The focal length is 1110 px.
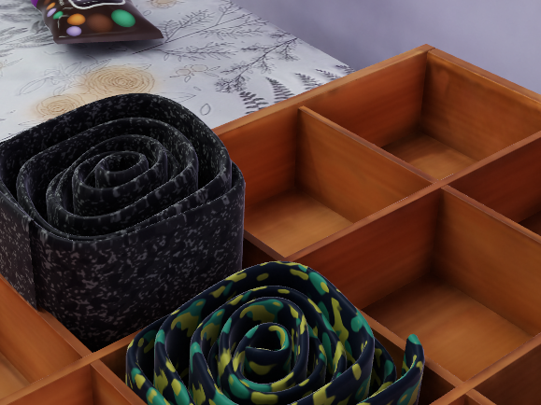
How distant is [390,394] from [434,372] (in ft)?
0.086

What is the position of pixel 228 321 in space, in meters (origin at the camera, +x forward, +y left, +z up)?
(0.360, 0.014, -0.039)

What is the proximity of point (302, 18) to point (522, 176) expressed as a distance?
30.1 cm

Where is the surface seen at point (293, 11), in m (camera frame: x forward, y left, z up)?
(0.760, -0.016, 0.131)

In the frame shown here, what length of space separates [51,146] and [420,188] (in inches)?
5.99

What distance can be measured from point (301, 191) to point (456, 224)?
0.095 meters

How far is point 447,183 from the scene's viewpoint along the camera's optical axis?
0.451 m

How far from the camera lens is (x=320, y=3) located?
73.3 cm

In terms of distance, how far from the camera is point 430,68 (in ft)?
1.812

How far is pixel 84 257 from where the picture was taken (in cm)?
35.3

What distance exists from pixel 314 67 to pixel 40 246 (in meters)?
0.317

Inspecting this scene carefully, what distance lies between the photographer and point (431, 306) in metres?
0.453

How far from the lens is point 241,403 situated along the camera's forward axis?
1.116 feet

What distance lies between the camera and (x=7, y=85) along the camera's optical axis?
2.021 feet

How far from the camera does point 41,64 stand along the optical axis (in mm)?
639

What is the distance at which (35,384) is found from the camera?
34.5 centimetres

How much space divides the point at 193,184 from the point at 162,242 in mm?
30

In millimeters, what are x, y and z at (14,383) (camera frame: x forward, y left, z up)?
(406, 95, -67)
